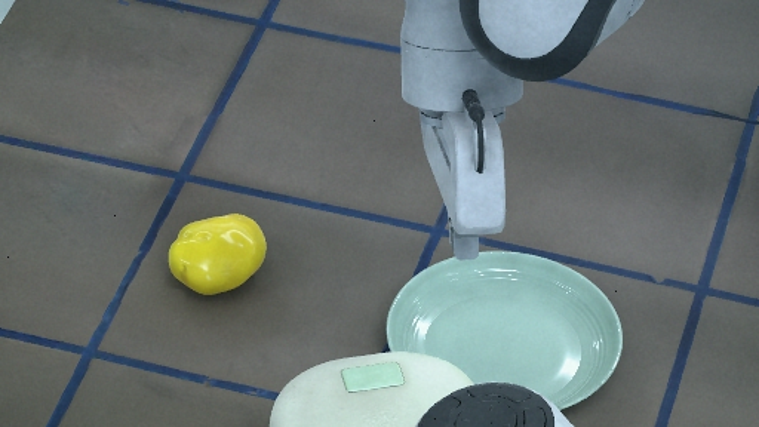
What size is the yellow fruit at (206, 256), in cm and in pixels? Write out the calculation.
True size ≈ 8.6 cm
Endpoints: (169, 266), (265, 242)
Apparent size = √((265 − 169)² + (266 − 242)²) = 99 px
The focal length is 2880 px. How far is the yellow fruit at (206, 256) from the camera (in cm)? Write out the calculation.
Distance = focal length × true size / apparent size = 2880 × 8.6 / 99 = 250.2 cm
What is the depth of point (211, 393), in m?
2.39
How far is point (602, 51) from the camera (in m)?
2.75
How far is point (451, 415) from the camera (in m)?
1.46
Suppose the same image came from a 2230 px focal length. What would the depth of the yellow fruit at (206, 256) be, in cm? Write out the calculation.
Distance = focal length × true size / apparent size = 2230 × 8.6 / 99 = 193.7 cm
